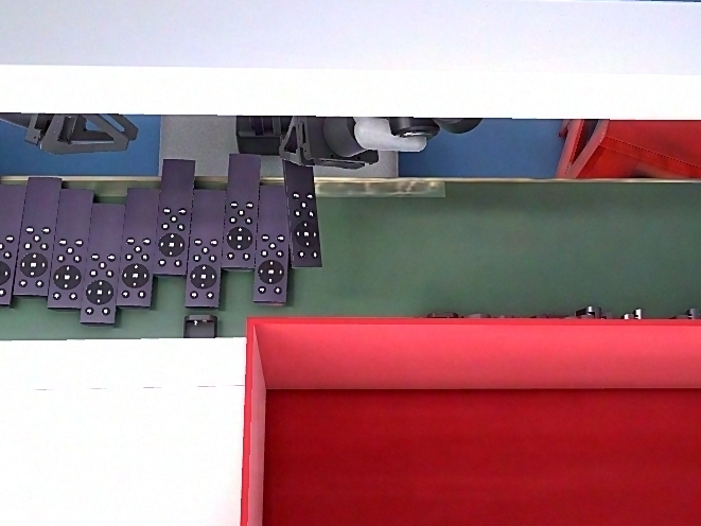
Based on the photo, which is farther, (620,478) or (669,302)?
(669,302)

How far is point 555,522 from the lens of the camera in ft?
3.03

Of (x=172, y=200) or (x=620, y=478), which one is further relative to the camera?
(x=172, y=200)

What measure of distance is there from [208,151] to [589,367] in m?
1.51

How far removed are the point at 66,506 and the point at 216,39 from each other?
53.1 cm

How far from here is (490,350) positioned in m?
0.87

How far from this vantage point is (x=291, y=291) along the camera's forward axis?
5.035ft

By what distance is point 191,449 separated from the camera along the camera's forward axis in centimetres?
95.0

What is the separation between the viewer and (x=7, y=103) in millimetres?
541

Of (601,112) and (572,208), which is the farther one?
(572,208)

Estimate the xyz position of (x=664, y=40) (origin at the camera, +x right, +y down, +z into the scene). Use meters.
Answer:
(0.147, -0.104, 0.527)

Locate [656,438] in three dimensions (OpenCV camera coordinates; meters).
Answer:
(0.261, 0.150, 0.952)

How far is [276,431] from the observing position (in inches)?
37.40

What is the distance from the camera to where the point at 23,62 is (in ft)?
1.69

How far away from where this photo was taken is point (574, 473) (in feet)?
3.08

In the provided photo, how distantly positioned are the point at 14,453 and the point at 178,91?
20.19 inches

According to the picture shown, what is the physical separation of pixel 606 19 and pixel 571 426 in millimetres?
498
